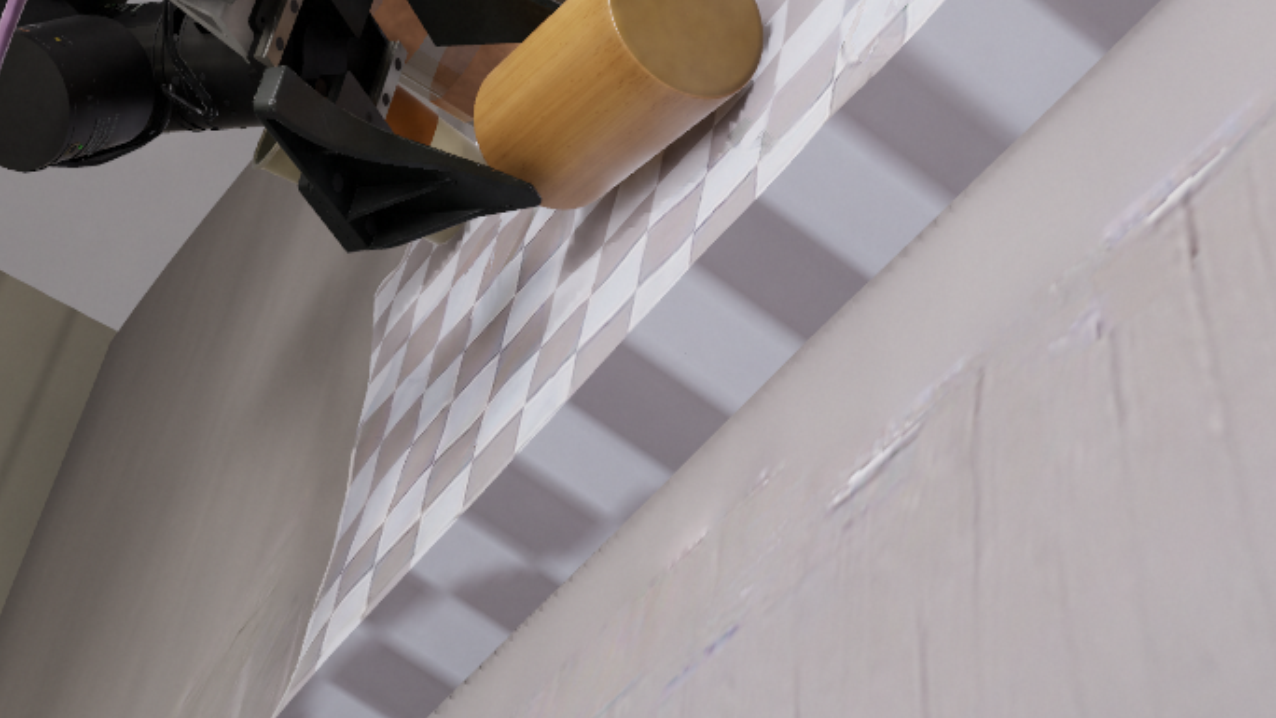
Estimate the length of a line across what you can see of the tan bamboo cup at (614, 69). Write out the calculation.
Real span ≈ 7.0 cm
Opposite edges: (557, 9), (678, 137)
Span in the image = √((678 − 557)² + (137 − 9)²) = 176 px
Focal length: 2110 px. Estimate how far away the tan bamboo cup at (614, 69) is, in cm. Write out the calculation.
Depth = focal length × real span / span in the image = 2110 × 7.0 / 176 = 83.9 cm
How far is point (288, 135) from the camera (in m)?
0.837
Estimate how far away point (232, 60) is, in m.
0.884
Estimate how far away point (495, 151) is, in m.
0.885
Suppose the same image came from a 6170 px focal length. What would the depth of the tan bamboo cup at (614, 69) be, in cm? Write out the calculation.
Depth = focal length × real span / span in the image = 6170 × 7.0 / 176 = 245.4 cm
